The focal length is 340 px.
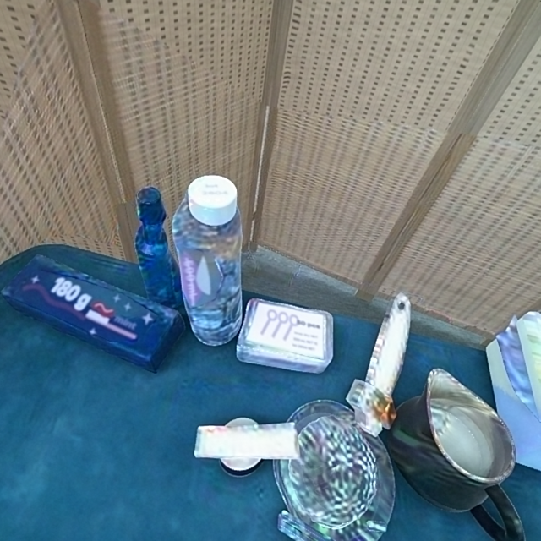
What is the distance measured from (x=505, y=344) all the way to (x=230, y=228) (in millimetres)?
286

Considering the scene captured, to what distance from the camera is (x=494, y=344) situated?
1.180ft

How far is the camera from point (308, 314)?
1.139ft

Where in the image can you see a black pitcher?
(456, 461)

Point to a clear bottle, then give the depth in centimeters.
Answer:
[217,286], 27.6 centimeters

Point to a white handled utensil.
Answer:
(367,407)

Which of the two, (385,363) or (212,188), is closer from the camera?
(212,188)

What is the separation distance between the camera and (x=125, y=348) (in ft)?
0.97

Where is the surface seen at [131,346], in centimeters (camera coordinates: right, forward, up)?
(-12.1, 29.5, -6.6)

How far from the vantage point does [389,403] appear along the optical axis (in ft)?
1.02

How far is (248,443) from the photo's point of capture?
0.25m

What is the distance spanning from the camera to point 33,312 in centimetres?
32.0

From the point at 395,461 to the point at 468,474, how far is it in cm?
6.3

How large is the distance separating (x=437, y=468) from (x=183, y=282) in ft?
0.81

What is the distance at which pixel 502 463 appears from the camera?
265 mm

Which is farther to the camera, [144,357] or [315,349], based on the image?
[315,349]

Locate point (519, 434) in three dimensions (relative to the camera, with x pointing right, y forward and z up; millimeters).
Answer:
(219, 298, -144)

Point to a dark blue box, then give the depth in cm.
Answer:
[40, 290], 31.9 cm

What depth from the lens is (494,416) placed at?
0.27 meters

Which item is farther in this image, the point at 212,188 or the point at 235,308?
the point at 235,308

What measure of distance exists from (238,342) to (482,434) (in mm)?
237
